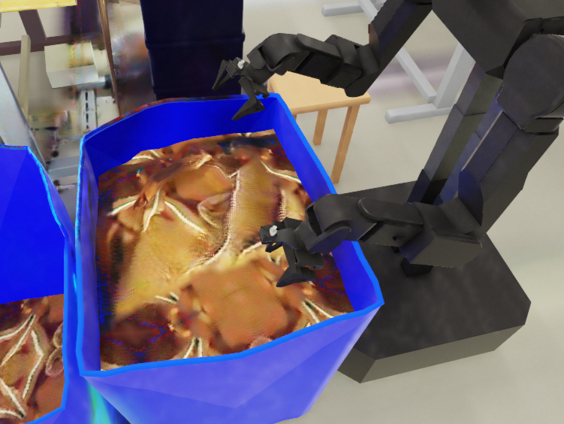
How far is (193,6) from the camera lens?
6.025 ft

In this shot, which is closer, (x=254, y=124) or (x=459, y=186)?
(x=459, y=186)

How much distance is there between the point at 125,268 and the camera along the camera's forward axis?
1021mm

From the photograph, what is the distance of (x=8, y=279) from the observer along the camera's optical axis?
1391 millimetres

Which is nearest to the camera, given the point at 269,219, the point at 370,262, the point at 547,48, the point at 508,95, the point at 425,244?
the point at 547,48

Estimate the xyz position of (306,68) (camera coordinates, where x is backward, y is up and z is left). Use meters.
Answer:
(-1.187, 0.343, -0.055)

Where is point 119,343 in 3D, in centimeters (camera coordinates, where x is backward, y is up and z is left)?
(-91.6, -26.1, 32.1)

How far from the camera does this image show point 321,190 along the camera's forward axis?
1.118 m

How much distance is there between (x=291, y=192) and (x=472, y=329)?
0.734 meters

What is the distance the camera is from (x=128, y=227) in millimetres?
1089

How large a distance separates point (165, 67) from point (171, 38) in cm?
13.1

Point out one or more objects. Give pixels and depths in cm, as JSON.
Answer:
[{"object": "off-white box", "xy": [77, 59], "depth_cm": 236.0}, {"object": "light grey slotted bar", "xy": [87, 95], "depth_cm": 230.9}]

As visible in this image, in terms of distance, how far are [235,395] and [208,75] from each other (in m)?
1.465

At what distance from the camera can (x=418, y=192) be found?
1405mm

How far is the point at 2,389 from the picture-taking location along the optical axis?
1.282 meters

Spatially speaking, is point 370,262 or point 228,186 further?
point 370,262

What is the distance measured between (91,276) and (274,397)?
0.542m

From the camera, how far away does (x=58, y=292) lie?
4.907 feet
